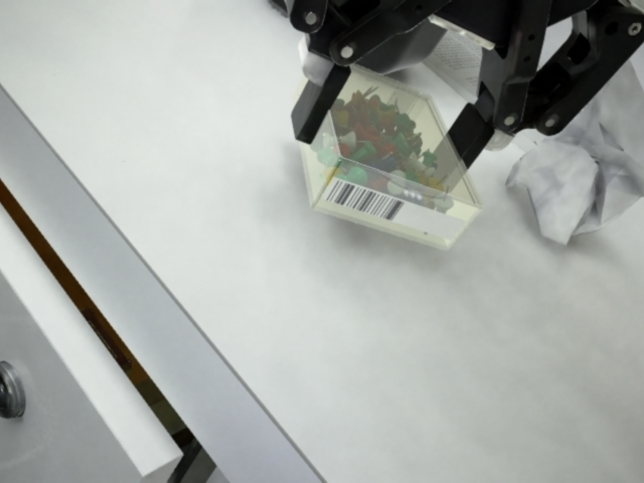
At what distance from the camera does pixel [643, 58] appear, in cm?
65.9 centimetres
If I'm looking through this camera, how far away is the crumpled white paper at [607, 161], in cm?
40.1 centimetres
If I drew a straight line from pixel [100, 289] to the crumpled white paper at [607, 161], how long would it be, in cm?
30.3 centimetres
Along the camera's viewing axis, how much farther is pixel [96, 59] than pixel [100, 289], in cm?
6.2 centimetres
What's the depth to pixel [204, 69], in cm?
35.7 centimetres
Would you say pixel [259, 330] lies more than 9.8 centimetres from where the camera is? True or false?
true
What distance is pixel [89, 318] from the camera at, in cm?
31.0 centimetres
